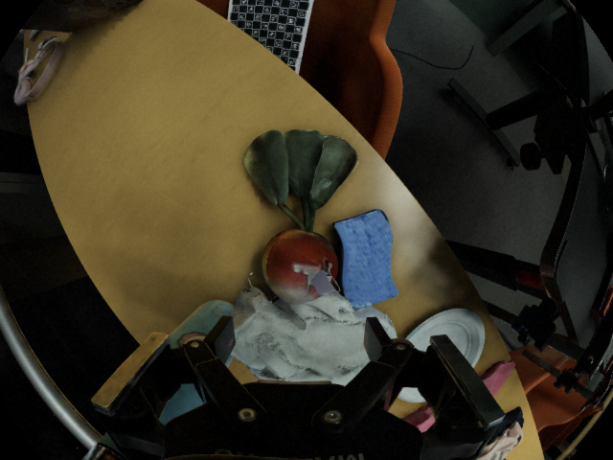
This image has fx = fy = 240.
From the tips of the fingers, how far is it to point x=442, y=307 (cm)? Return JSON. Answer: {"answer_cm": 24}
From the tips of the fingers, how far is it to point x=315, y=108 (cm)? Return JSON. Answer: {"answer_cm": 24}
From the tips of the fingers, how far is it to point x=432, y=257 (cm)? Return JSON. Answer: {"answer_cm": 22}
